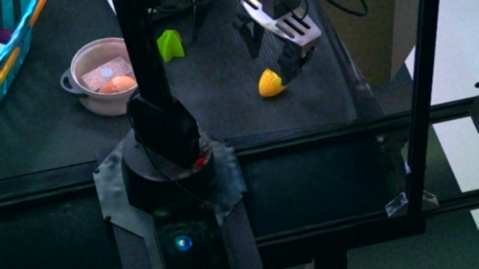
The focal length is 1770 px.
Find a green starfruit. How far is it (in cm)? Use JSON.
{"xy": [173, 36], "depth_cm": 266.1}
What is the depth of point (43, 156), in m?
2.553
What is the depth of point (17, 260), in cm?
243.0
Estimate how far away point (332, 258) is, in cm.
251.1
